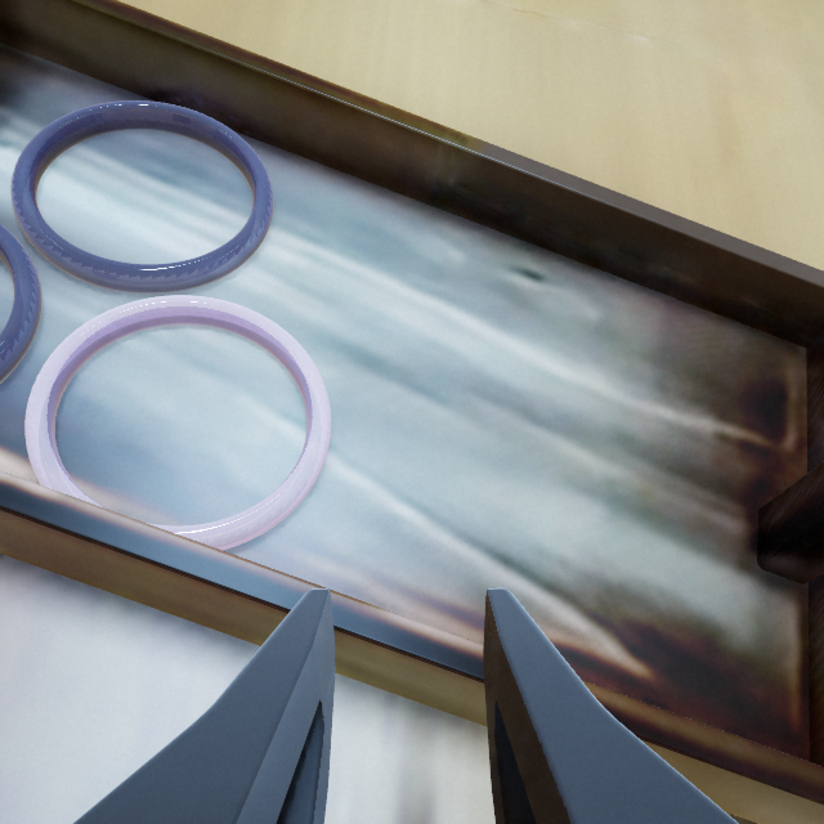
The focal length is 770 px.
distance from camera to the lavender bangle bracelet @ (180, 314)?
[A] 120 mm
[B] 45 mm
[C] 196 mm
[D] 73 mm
C

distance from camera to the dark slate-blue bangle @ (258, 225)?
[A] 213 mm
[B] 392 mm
A

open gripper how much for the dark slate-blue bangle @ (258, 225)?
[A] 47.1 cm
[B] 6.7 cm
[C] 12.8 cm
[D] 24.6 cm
B

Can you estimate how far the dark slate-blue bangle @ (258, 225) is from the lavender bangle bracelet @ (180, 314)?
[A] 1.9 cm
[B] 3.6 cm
B

